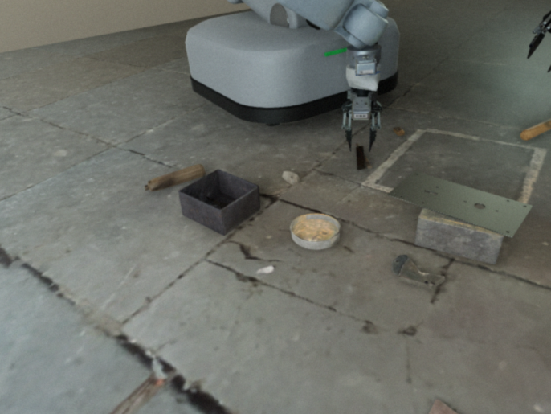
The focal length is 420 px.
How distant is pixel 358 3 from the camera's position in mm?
831

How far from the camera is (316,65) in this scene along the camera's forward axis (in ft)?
3.63

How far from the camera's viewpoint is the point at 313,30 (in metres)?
1.13

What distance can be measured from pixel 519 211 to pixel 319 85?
2.040 ft

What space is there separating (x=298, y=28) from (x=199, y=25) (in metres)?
0.38

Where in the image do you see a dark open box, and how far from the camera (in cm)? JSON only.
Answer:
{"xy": [224, 182], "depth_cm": 93.4}

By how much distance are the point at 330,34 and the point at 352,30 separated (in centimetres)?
28.1

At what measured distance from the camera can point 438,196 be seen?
2.524 ft

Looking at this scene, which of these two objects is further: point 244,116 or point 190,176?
point 244,116

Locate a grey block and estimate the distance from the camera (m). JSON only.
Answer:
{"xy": [438, 226], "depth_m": 0.713}

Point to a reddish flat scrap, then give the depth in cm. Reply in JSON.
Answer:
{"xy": [440, 411], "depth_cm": 50.0}

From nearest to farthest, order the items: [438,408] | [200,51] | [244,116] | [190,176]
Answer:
1. [438,408]
2. [190,176]
3. [244,116]
4. [200,51]

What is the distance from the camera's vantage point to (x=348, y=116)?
3.235 feet

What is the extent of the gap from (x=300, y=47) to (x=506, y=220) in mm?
660

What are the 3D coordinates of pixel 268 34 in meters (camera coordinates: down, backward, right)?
(-0.470, -1.126, -0.019)

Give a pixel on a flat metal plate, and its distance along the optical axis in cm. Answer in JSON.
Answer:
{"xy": [489, 216], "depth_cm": 70.7}

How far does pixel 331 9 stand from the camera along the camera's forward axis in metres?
0.81

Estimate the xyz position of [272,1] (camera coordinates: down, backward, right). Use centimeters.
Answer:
(-59.5, -119.1, -0.8)

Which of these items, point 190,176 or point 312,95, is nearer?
point 190,176

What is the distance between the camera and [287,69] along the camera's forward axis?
3.526ft

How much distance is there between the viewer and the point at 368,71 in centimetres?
85.3
